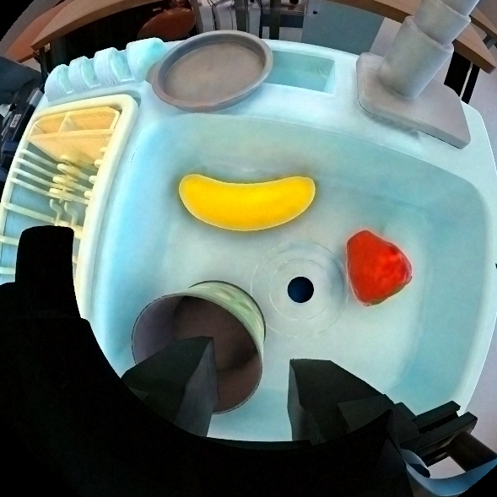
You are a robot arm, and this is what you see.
### Which way is the yellow dish rack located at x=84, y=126, left or right of the gripper jaws?
a. left b. right
a.

### Which way is the gray faucet located at x=443, y=119, left or right of the gripper jaws?
a. right b. left
a.

### Which way is the red strawberry, left or right of the gripper jaws?
a. left b. right
b.

### Which way is the point at x=102, y=149, left or right of the gripper jaws?
a. right b. left
b.

